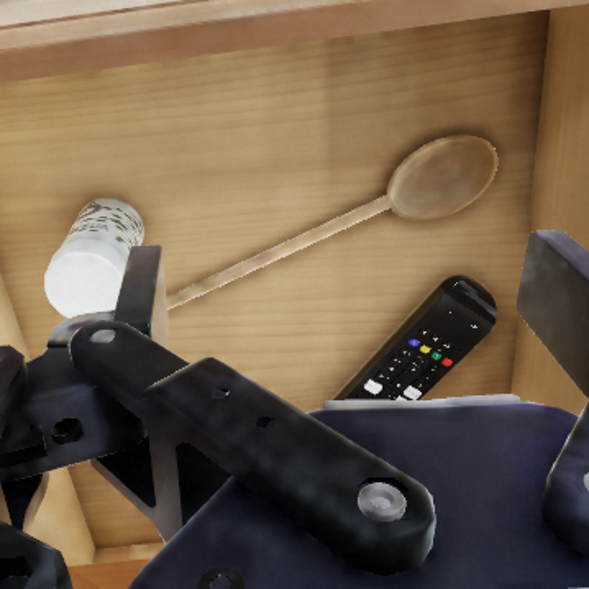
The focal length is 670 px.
Operator: Horizontal and vertical move so the jaws point at the black remote control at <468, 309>?
Robot: 0.121 metres right and 0.130 metres down in the tool frame.
Operator: Please give the horizontal and the vertical move that line up the jaws with the surface at <181, 0>.
Robot: Move the gripper 0.042 metres left and 0.047 metres up.
Operator: In the image seen by the wrist camera, must the arm shift upward or downward to aim at the surface at <91, 305>?
Robot: I'd say down.
Operator: Operator check: the surface at <91, 305> left or right of TCP?
Robot: That's left.
Operator: How much approach distance remains between the fingertips and the wooden spoon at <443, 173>?
Robot: Still 0.213 metres.
Operator: How far to the left or right of where the gripper is pointing is the wooden spoon?
Robot: About 0.099 metres right, I think.
Operator: How far does the hand need to go straight ahead to be even with the black remote control?
Robot: 0.196 metres or so.
